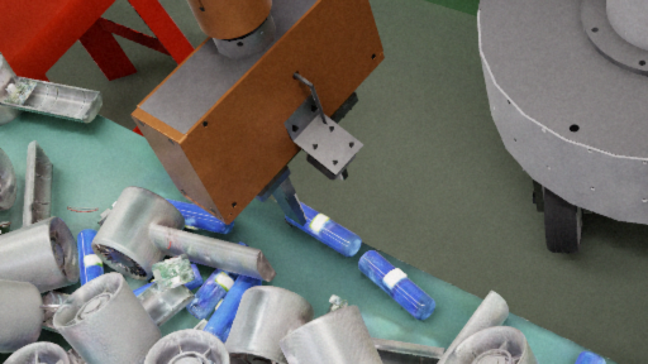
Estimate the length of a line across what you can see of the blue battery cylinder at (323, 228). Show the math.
Actual size ≈ 1.8 cm
Edges: (318, 239), (330, 217)
Size in the image = √((330 - 318)² + (239 - 217)²) = 25 px
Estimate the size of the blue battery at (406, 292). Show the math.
Actual size ≈ 6.4 cm
Edges: (363, 255), (431, 314)
Size in the image = √((431 - 363)² + (314 - 255)²) = 90 px
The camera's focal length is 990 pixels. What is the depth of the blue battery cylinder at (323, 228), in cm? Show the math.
Depth = focal length × actual size / size in the image = 990 × 1.8 / 25 = 71.3 cm
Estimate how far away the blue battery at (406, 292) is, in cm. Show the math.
Depth = focal length × actual size / size in the image = 990 × 6.4 / 90 = 70.4 cm
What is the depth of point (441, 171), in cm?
168.6
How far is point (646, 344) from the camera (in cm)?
141.4
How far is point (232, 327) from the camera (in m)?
0.657
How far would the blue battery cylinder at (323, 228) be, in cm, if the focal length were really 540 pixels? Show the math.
Depth = focal length × actual size / size in the image = 540 × 1.8 / 25 = 38.9 cm
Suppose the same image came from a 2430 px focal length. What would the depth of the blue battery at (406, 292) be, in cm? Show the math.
Depth = focal length × actual size / size in the image = 2430 × 6.4 / 90 = 172.8 cm
